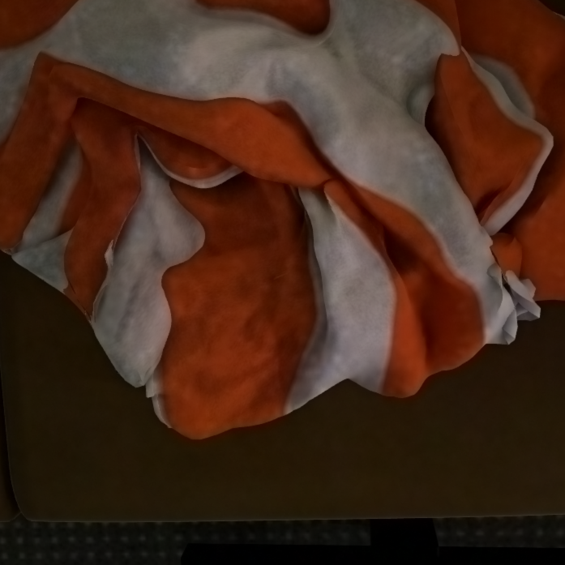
Point (333, 253) sits 477 mm from the camera.
Along the camera's viewing axis, point (519, 79) is 528 mm out.
Between point (320, 241) and point (151, 421), the one lying at greater depth is point (151, 421).
